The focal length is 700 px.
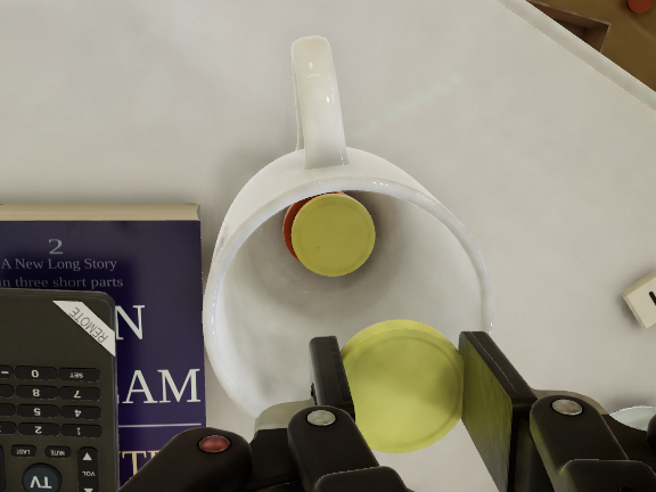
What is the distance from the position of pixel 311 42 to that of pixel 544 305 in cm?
17.0

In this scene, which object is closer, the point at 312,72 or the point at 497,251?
the point at 312,72

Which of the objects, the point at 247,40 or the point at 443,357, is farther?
the point at 247,40

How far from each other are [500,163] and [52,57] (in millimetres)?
183

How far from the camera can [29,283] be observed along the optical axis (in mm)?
256

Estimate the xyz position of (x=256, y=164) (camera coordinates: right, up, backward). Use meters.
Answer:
(-0.029, 0.033, -0.283)

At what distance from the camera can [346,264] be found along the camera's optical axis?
279 millimetres

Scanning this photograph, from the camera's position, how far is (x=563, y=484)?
0.344ft

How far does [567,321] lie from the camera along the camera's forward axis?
31.5cm

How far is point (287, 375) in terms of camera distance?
23.9 cm

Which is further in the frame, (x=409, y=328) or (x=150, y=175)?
(x=150, y=175)

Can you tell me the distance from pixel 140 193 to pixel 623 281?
210 millimetres

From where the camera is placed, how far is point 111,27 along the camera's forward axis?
0.263 m

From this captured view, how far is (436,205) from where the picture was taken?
190 millimetres

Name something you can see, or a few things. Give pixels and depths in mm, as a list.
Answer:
- black remote (65,398): 243 mm
- yellow token (334,239): 276 mm

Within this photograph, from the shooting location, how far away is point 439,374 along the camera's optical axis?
6.54 inches

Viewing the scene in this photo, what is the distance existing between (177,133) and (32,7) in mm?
71

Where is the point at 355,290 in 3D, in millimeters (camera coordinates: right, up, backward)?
(11, -19, -292)
